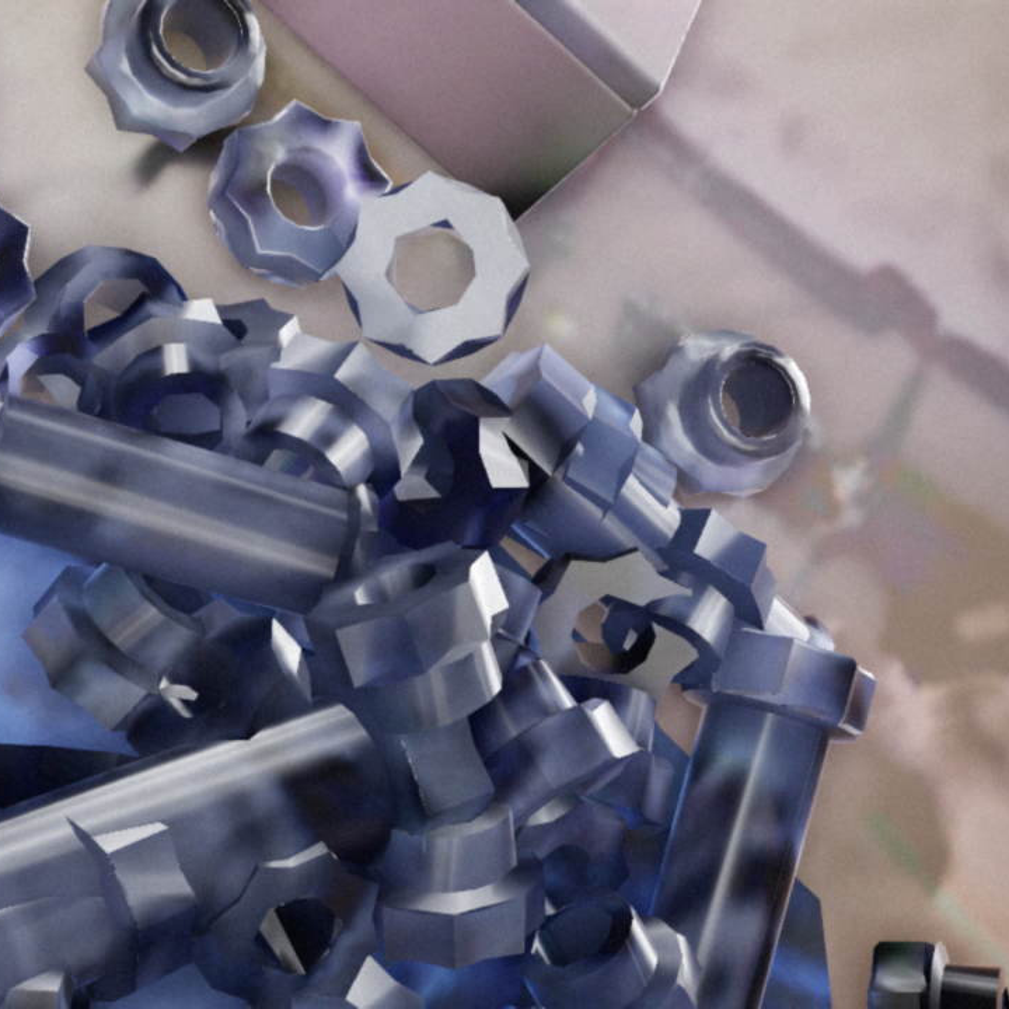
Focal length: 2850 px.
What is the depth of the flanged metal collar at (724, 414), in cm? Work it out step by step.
Real span: about 1.8 cm
Opposite edges: (711, 332), (738, 495)
Apparent span = sqrt((738 - 711)^2 + (495 - 332)^2) = 165 px
Distance from the camera = focal length * real span / apparent span = 2850 * 1.8 / 165 = 31.1 cm
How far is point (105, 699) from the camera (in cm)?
27.8
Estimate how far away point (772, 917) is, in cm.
29.7
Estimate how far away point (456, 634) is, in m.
0.264
